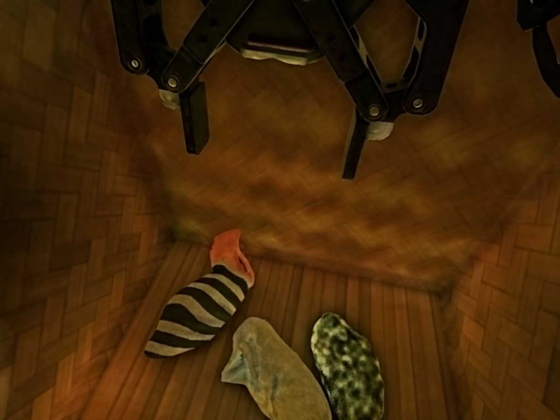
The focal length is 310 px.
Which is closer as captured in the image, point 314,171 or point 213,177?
point 314,171

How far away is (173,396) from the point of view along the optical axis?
24.7 centimetres

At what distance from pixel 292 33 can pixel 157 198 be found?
0.742 feet

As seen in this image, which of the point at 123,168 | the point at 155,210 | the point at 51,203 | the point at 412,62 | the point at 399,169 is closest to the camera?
the point at 412,62

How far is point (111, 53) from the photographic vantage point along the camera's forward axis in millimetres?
210

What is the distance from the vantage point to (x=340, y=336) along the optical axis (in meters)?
0.264

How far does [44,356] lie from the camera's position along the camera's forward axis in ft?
0.660

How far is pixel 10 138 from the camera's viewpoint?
157 millimetres

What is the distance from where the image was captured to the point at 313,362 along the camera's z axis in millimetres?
269

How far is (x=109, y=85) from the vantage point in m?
0.220

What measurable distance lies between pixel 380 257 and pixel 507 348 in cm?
11.9

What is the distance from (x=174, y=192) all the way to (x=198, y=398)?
0.593 feet

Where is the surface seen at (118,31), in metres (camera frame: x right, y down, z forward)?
(-0.074, -0.082, 0.142)

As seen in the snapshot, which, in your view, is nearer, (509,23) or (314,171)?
(509,23)

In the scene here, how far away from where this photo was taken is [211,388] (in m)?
0.252

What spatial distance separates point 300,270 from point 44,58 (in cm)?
26.5

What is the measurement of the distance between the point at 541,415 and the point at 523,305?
0.199 ft

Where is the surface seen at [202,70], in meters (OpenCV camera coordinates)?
(-0.042, -0.077, 0.170)

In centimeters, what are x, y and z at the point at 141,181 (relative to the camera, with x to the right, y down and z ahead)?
(-12.5, -2.6, 28.1)

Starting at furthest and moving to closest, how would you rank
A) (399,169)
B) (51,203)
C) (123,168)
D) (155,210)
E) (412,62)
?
(155,210) > (123,168) > (399,169) > (51,203) > (412,62)

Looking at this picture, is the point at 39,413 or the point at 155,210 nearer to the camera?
the point at 39,413

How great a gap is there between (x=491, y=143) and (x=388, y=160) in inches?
2.49

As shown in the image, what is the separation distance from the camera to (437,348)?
0.280m
